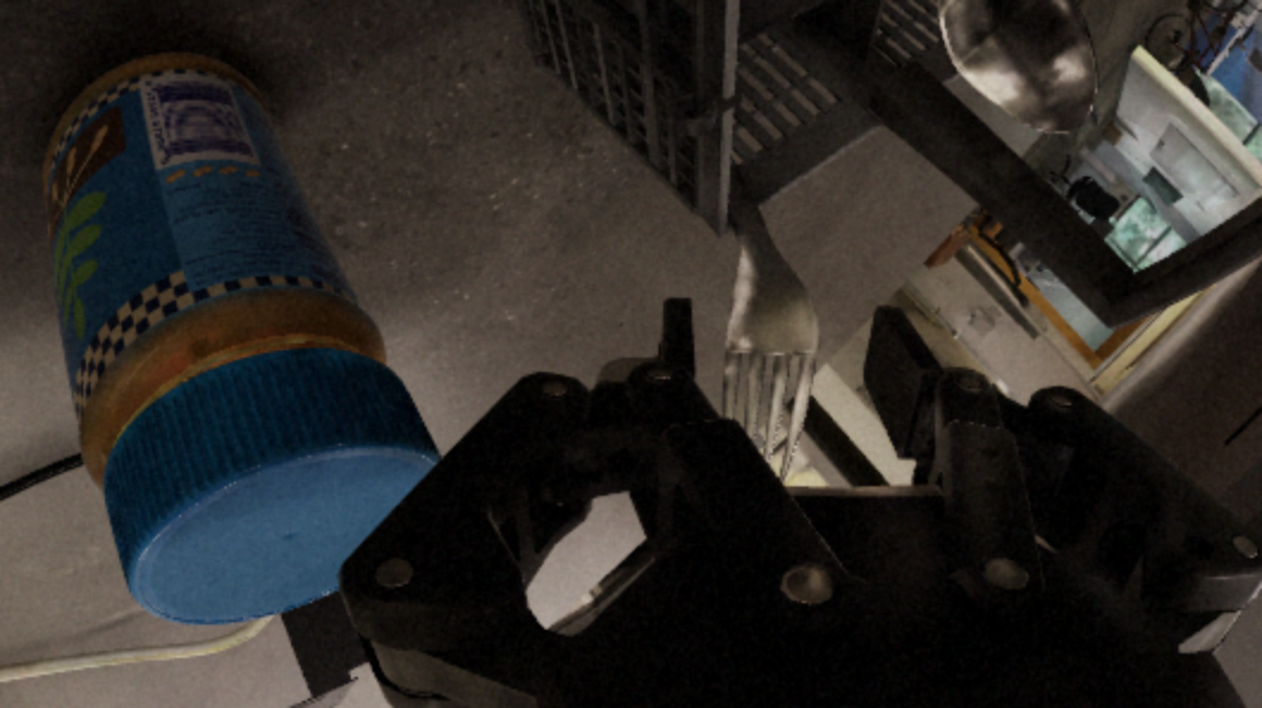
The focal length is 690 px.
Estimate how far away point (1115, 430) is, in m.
0.110
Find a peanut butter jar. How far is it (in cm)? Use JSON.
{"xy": [242, 253], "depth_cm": 10.9}
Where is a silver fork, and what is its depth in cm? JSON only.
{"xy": [781, 303], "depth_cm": 16.8}
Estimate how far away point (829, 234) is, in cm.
65.1
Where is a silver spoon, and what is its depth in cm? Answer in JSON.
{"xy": [1000, 20], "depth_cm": 14.5}
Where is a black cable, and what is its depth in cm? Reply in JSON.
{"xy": [46, 475], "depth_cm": 18.0}
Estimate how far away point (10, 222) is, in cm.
12.4
